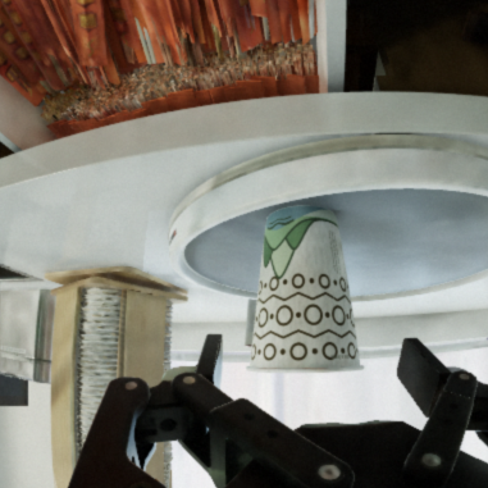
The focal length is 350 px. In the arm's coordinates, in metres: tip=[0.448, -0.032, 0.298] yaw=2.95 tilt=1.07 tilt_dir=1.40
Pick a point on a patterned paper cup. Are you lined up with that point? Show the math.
Patterned paper cup: at (290, 284)
Going straight down, the gripper lands at: (289, 11)
Offset right in the image ≈ -0.002 m
Offset up in the image ≈ -0.060 m
Image right, in the arm's axes = (cos(yaw), sin(yaw)) = (cos(2.95), sin(2.95)) = (-0.982, 0.190)
Image up, in the arm's axes = (-sin(yaw), cos(yaw)) = (-0.190, -0.982)
Move = offset right * image right + offset up * image up = -0.002 * (-0.982, 0.190) + (-0.060) * (-0.190, -0.982) = (0.013, 0.059) m
Goal = tip + move = (0.448, -0.032) + (0.013, 0.059) = (0.461, 0.027) m
Distance to move = sqrt(0.013^2 + 0.059^2) = 0.060 m
Lined up (within 0.02 m)? 0.060 >= 0.02, so no
